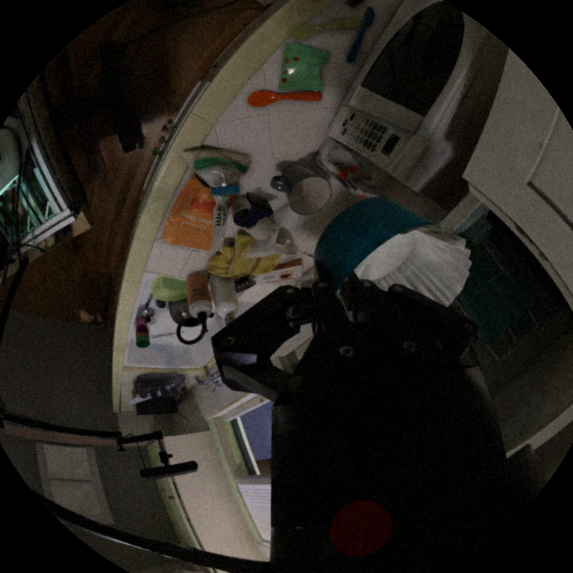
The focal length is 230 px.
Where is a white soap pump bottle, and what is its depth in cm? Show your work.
Location: (226, 297)
Opposite edges: (212, 297), (235, 291)
Apparent size = √((235 − 212)² + (297 − 291)²) = 24 px
Real size ≈ 6.8 cm
Depth = focal length × real size / apparent size = 230 × 6.8 / 24 = 65.2 cm
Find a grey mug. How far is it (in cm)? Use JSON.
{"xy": [305, 198], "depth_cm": 49.8}
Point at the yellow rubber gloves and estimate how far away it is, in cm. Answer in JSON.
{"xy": [231, 269], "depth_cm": 59.8}
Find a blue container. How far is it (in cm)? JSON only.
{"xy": [336, 241], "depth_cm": 14.6}
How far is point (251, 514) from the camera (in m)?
0.784
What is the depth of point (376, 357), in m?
0.081
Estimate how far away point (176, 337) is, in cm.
116.1
